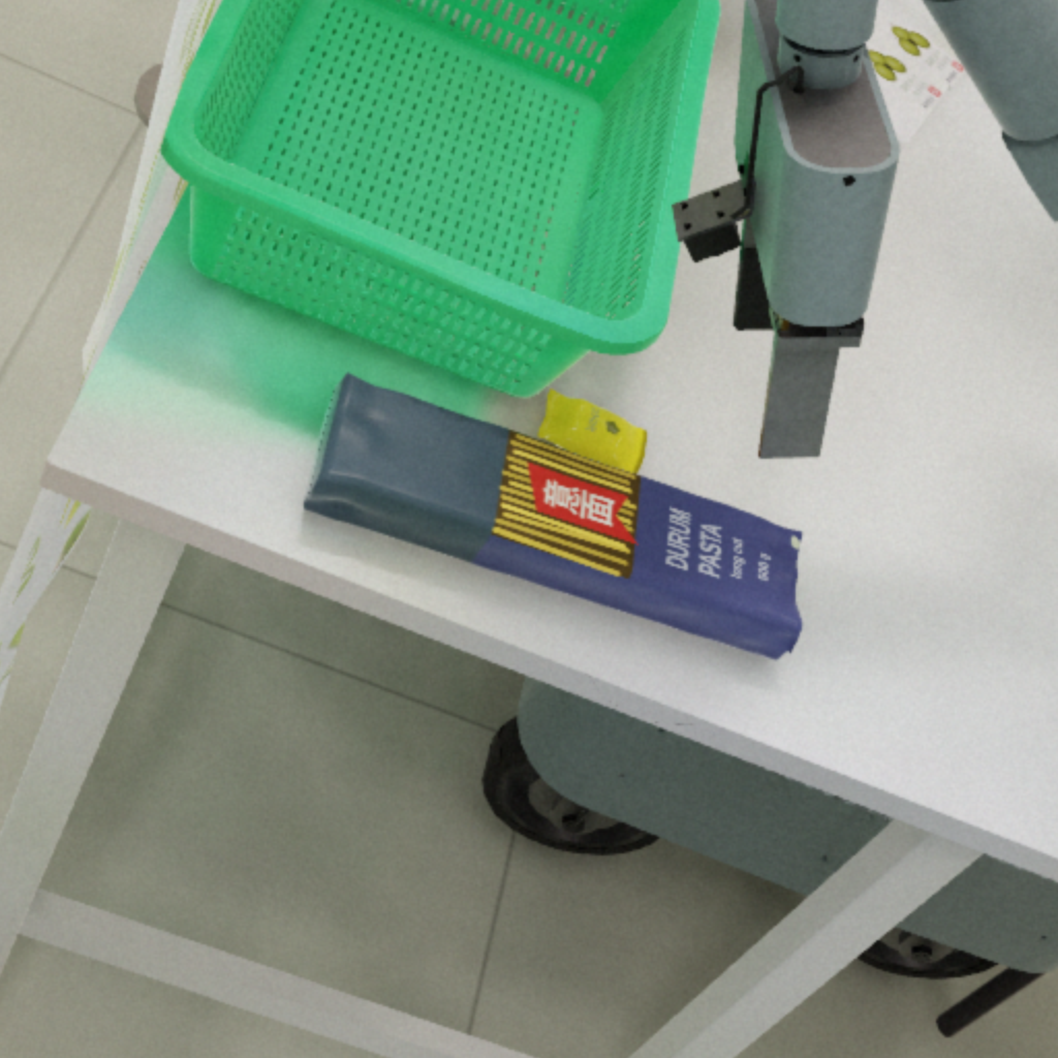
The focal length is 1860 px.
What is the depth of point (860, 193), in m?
0.757
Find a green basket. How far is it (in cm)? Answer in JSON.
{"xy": [623, 110], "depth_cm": 116.8}
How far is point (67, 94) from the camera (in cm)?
205.3
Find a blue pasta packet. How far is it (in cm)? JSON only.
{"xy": [742, 583], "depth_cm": 95.9}
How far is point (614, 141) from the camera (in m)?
1.148
